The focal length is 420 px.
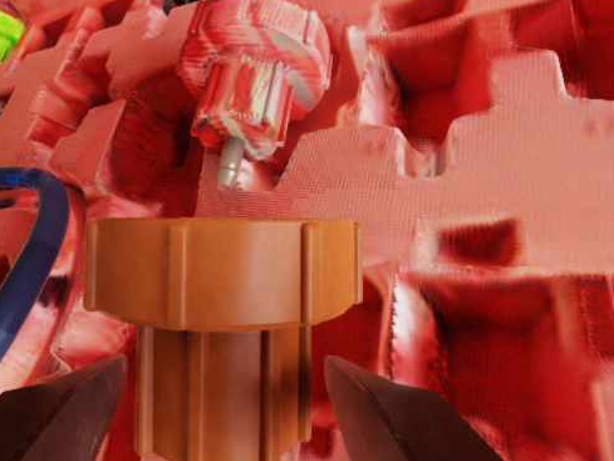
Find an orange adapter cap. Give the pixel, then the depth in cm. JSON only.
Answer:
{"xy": [232, 374], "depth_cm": 8.3}

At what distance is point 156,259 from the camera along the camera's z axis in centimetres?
7.0

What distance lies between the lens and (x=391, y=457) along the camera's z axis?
0.07 m

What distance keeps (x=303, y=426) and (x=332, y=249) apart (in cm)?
4.3

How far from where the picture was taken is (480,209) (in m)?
0.14

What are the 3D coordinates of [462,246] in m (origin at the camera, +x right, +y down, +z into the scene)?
(0.048, 0.004, 0.144)

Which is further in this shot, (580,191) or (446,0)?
(446,0)

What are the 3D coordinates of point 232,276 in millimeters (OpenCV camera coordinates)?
(-13, 8, 71)

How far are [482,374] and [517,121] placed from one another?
0.08 metres

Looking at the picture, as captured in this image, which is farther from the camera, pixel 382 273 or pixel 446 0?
pixel 446 0

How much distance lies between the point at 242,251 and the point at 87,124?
0.20m

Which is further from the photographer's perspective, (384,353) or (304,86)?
(304,86)

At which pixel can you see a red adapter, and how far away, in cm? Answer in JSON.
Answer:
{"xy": [241, 67], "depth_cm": 15.6}

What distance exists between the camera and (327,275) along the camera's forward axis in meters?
0.08

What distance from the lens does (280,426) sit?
0.09 m

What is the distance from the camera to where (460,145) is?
0.15m

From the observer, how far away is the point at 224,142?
166 mm

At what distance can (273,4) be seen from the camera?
6.05 inches

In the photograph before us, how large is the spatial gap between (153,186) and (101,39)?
119 millimetres
